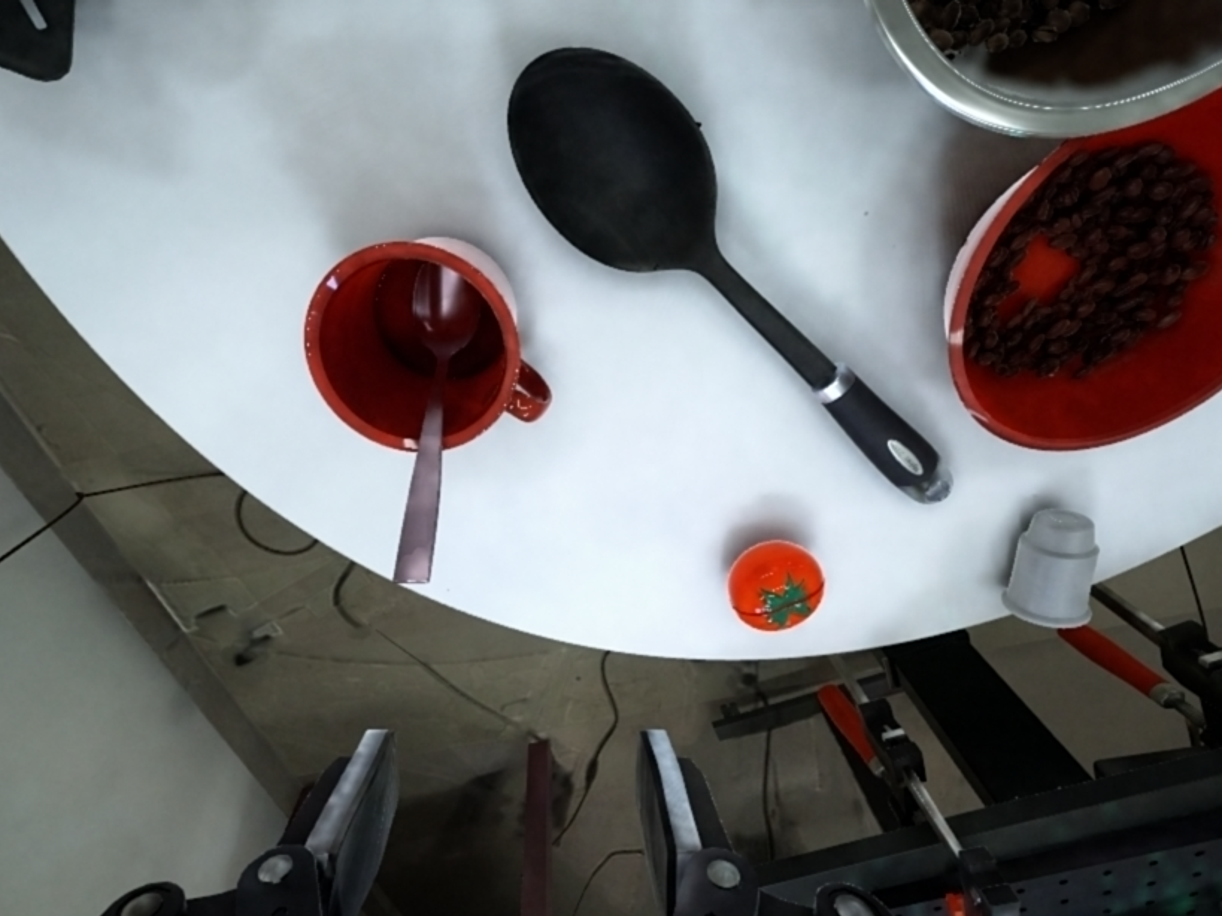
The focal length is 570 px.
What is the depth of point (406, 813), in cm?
173.5
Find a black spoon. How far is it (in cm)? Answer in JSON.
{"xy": [634, 173], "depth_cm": 27.9}
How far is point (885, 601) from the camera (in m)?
0.411
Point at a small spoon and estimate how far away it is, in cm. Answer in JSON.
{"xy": [440, 317], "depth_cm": 29.6}
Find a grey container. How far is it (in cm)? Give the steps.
Location: (1040, 593)
Endpoints: (1043, 626), (1058, 509)
Span in pixels = √((1058 - 1043)² + (626 - 509)²) = 118 px
True span ≈ 7.7 cm
Depth = focal length × true span / span in pixels = 570 × 7.7 / 118 = 37.2 cm
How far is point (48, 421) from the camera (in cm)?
112.5
